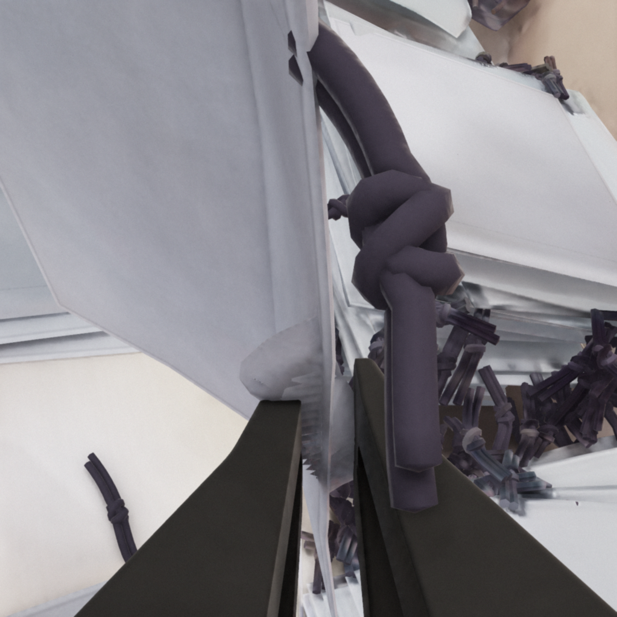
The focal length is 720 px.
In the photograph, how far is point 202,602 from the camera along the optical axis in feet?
0.205

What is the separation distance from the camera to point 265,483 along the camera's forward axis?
0.267 feet

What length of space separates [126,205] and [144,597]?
13.2 centimetres

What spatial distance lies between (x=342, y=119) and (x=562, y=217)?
0.316 meters

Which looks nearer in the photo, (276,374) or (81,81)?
(276,374)

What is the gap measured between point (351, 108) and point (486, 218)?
27.7 cm

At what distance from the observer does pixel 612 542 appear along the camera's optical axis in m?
0.307

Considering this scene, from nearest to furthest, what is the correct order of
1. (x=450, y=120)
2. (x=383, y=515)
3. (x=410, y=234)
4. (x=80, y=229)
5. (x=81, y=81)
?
(x=410, y=234), (x=383, y=515), (x=81, y=81), (x=80, y=229), (x=450, y=120)

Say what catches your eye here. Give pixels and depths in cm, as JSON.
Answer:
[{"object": "grey pouch", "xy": [193, 190], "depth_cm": 15.7}]

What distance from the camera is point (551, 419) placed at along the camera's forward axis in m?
0.364

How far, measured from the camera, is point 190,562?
0.222ft

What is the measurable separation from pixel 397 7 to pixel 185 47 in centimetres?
45.4

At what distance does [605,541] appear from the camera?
305 mm

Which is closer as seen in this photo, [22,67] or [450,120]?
[22,67]

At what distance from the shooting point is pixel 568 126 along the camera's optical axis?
432 millimetres

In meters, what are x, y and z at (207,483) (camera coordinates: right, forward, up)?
(-0.011, 0.081, -0.020)

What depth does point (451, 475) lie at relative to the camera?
0.083 m

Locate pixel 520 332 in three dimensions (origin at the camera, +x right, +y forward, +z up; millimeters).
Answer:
(112, 380, -13)
